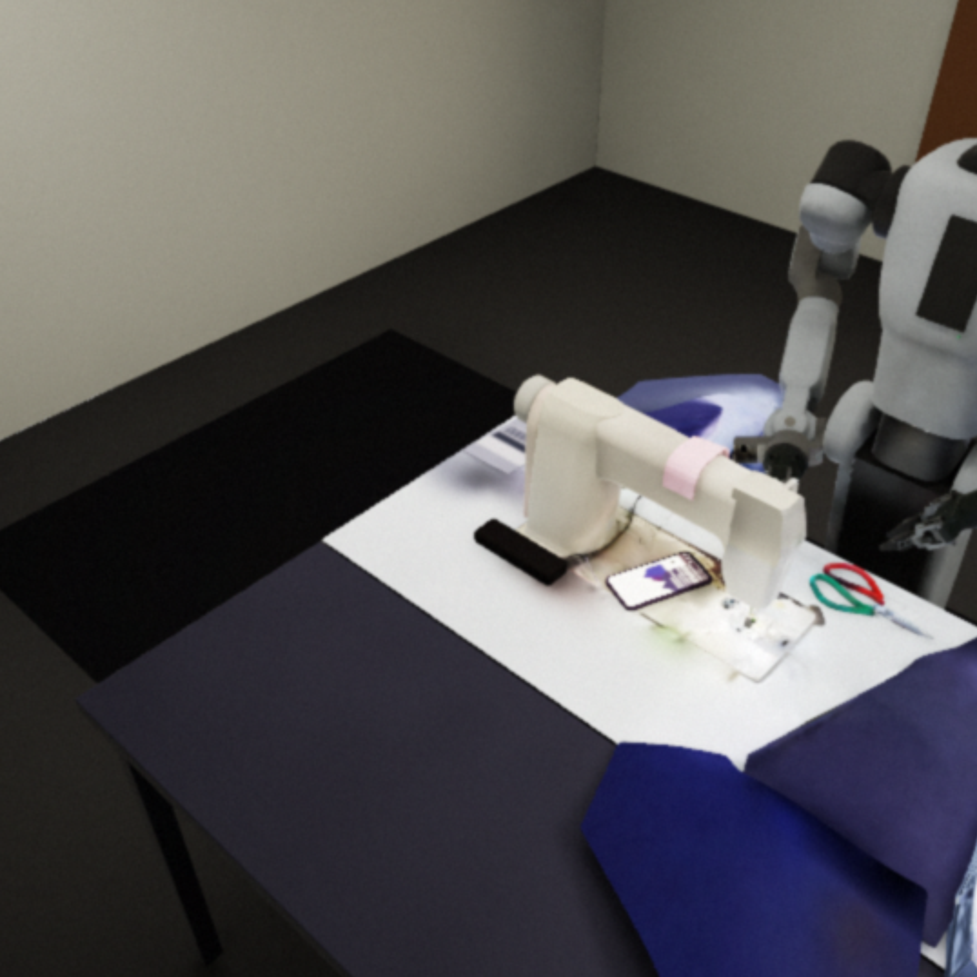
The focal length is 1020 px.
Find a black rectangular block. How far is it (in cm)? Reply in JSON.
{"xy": [503, 547], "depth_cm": 165.6}
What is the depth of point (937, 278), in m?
1.389
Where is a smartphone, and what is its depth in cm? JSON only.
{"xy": [634, 592], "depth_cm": 160.0}
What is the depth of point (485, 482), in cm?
182.6
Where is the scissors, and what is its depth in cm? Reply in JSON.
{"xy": [878, 596], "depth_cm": 159.2}
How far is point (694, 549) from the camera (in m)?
1.692
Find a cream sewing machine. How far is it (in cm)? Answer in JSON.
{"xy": [747, 503], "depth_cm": 140.5}
